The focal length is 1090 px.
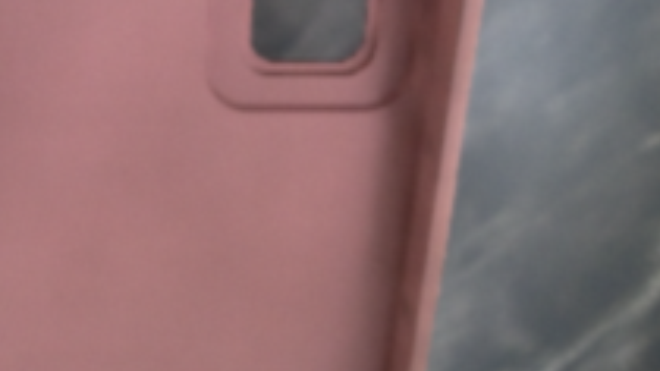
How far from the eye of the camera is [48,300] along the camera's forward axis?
0.411 feet

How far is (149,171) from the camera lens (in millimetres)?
120

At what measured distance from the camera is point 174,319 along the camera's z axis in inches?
5.10

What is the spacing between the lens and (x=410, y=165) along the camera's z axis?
0.125 metres

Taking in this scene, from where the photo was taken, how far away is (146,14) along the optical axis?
0.366ft

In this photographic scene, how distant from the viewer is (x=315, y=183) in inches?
4.90

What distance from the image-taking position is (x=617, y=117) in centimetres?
13.2

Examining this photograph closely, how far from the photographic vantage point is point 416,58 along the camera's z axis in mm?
120

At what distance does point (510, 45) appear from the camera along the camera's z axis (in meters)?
0.126
